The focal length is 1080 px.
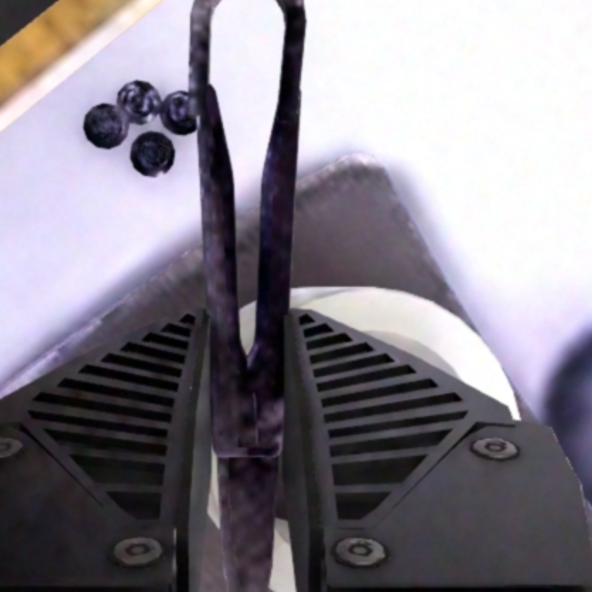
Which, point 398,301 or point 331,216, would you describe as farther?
point 331,216

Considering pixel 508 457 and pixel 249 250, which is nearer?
pixel 508 457

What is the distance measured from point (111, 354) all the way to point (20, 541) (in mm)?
48

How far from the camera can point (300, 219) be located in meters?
0.258

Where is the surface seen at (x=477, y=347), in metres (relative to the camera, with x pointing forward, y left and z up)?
(0.219, -0.036, -0.010)

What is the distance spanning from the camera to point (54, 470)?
0.117m

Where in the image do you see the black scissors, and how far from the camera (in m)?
[239,464], 0.169 m

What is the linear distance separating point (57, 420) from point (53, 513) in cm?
2.3

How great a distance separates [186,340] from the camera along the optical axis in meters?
0.154

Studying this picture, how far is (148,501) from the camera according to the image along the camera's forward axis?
113 mm

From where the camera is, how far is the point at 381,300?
0.215 metres

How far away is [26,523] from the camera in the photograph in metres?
0.106

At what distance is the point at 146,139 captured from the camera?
0.813 ft

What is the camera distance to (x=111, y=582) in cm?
9.6

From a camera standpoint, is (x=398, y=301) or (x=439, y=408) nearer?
(x=439, y=408)

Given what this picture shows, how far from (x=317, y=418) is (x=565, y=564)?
3.7 centimetres

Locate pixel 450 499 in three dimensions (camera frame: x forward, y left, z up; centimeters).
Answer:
(11.3, -1.6, -2.0)

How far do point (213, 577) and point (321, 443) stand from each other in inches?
5.54
